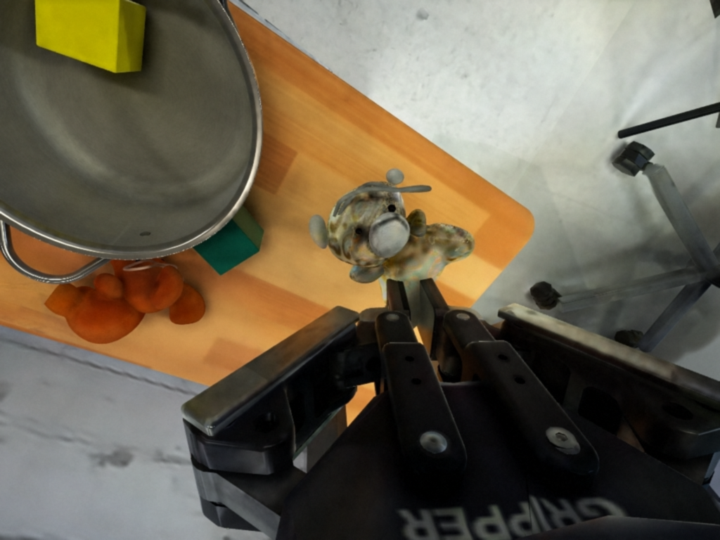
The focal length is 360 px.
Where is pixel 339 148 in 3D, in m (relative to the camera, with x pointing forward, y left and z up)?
(0.218, 0.012, 0.072)

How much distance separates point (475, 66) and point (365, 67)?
22.3cm

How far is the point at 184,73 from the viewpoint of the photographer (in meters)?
0.187

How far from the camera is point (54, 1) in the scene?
144 mm

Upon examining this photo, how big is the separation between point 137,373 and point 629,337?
1.322m

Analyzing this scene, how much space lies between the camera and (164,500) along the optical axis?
21.9 centimetres

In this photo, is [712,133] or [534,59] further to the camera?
[712,133]

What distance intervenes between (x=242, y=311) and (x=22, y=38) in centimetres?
18.4

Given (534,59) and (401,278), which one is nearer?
(401,278)

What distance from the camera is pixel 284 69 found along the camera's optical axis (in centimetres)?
19.3

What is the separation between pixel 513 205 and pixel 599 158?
797mm

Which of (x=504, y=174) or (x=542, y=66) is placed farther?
(x=504, y=174)

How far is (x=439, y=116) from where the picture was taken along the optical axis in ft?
2.522

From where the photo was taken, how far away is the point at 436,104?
2.480 ft

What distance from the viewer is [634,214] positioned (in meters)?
0.956

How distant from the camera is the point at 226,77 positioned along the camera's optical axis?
191mm

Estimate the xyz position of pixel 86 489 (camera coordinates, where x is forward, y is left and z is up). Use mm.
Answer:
(203, 152, -122)

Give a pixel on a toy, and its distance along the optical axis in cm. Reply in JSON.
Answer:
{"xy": [403, 245], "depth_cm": 14.4}
